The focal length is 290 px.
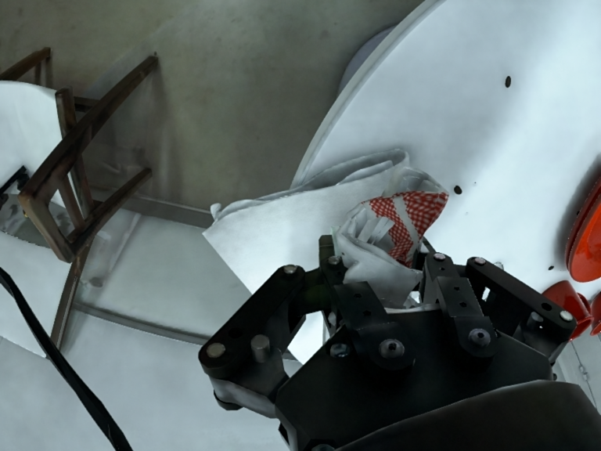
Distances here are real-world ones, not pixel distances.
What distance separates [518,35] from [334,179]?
17.9 centimetres

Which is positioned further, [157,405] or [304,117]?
[304,117]

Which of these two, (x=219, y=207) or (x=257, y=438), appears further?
(x=257, y=438)

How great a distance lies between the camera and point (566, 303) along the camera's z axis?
29.9 cm

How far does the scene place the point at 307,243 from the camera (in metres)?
0.230

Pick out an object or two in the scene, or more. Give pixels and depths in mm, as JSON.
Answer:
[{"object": "tea towel", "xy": [385, 227], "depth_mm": 113}]

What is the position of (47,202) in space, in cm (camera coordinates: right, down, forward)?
(-47.7, -4.3, 40.9)

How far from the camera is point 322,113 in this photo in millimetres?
904

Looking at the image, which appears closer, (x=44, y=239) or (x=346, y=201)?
(x=346, y=201)

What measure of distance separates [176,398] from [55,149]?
0.645m

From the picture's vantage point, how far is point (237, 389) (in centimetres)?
7.4

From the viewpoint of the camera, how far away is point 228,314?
0.870 meters

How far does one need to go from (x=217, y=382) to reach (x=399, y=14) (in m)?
0.956

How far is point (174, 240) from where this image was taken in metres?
1.006

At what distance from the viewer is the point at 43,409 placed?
43.0cm

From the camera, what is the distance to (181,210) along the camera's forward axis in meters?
1.125

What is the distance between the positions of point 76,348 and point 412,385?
2.894ft

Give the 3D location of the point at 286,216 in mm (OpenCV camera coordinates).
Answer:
(-10, -7, 216)
